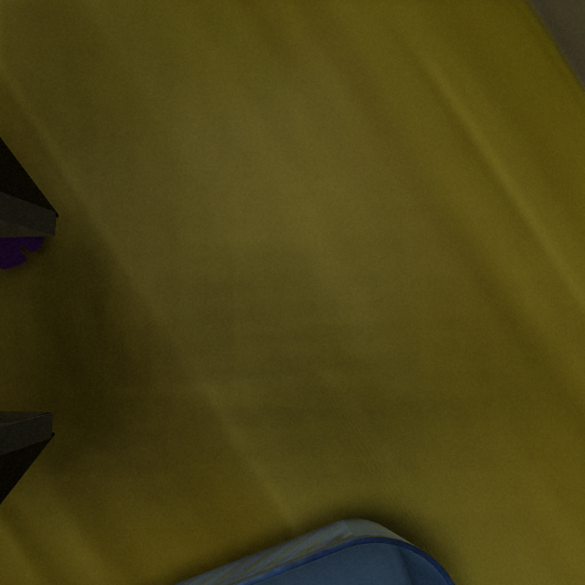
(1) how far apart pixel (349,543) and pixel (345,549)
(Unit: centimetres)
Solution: 4.2 centimetres
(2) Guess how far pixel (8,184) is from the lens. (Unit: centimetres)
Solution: 13.6 centimetres
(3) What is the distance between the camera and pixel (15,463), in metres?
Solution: 0.138 metres
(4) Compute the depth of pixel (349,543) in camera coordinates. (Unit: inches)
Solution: 6.8 inches
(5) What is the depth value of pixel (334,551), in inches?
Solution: 6.8 inches
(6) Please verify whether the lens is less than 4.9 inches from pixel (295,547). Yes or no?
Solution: No
